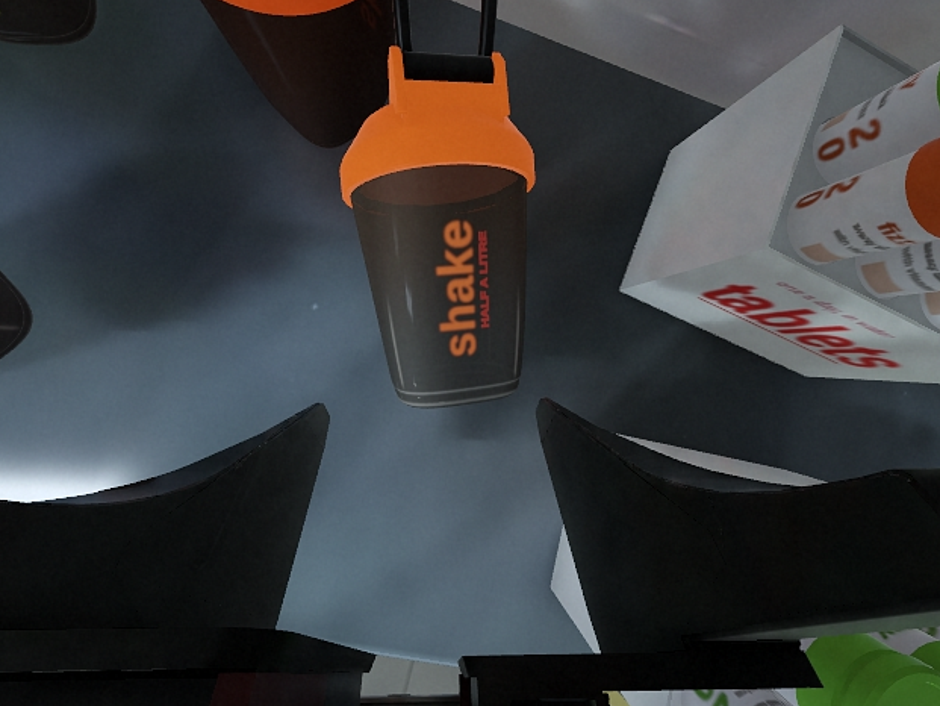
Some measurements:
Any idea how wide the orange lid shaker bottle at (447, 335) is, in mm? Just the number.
65

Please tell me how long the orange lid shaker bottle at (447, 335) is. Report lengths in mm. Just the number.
93

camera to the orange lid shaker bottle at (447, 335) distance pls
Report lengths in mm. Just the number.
144

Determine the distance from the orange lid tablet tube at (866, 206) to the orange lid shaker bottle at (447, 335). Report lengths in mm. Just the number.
145

